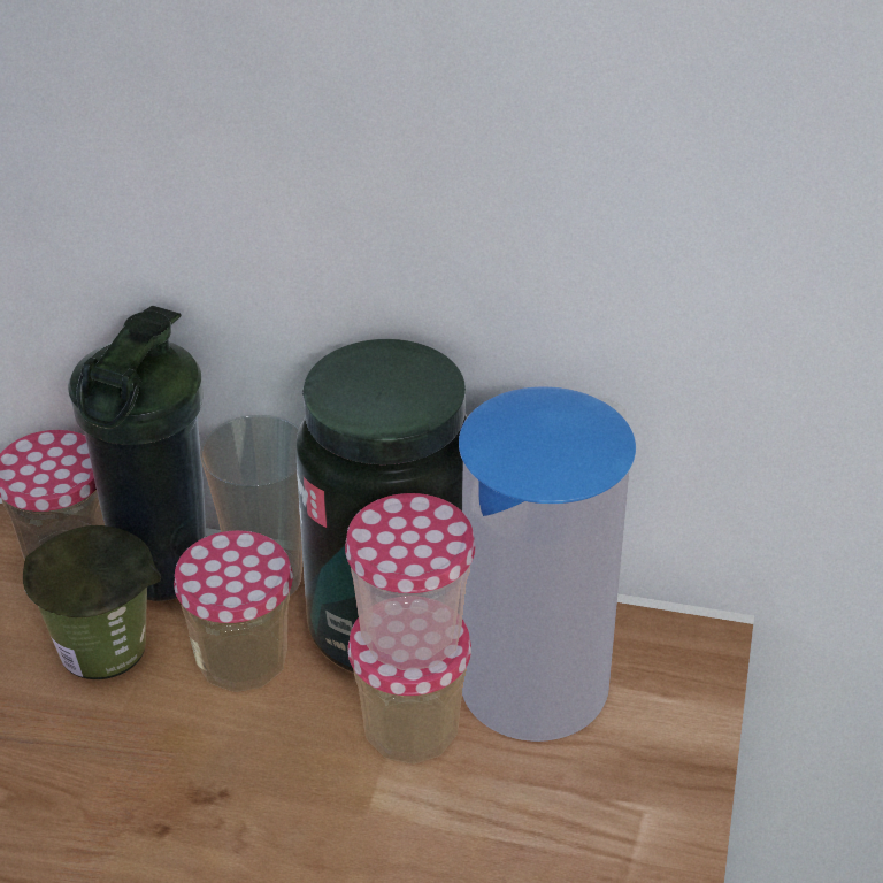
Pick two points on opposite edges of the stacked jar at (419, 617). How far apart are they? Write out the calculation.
True size ~ 7.1 cm
Edges: (358, 619), (461, 617)
Apparent size = sqrt((461 - 358)**2 + (619 - 617)**2) = 103 px
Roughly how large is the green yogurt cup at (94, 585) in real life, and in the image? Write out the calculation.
True size ~ 11.3 cm
Edges: (67, 531), (135, 665)
Apparent size = sqrt((135 - 67)**2 + (665 - 531)**2) = 150 px
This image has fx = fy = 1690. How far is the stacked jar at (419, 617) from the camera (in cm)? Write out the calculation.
Depth = focal length * true size / apparent size = 1690 * 7.1 / 103 = 116.5 cm
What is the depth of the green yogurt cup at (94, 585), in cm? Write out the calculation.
Depth = focal length * true size / apparent size = 1690 * 11.3 / 150 = 127.3 cm
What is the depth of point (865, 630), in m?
1.299
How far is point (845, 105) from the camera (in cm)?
102.6
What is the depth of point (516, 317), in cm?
118.4
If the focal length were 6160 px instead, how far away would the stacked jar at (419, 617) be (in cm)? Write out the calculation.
Depth = focal length * true size / apparent size = 6160 * 7.1 / 103 = 424.6 cm
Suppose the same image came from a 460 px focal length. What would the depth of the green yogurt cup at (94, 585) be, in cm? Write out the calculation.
Depth = focal length * true size / apparent size = 460 * 11.3 / 150 = 34.7 cm
